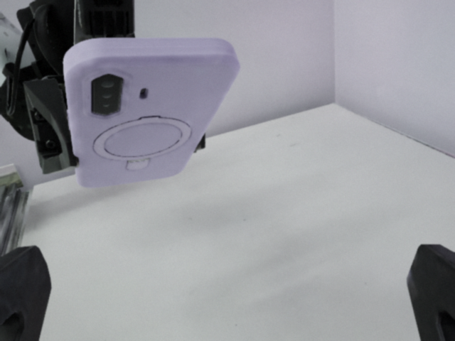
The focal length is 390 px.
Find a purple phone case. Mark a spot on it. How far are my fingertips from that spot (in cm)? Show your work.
Where the fingertips would meet: pixel (229, 267), depth: about 9.7 cm
Purple phone case: pixel (155, 121), depth: about 20.2 cm
Ahead = object depth - fingertip depth = 20.2 - 9.7 = 10.5 cm
Right of the fingertips: about -3.8 cm
Down from the fingertips: about -5.0 cm
Distance = sqrt(ahead^2 + right^2 + down^2) = sqrt(10.5^2 + (-3.8)^2 + (-5.0)^2) = 12.2 cm
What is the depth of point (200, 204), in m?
0.638
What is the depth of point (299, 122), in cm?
87.7
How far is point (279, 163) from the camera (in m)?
0.719
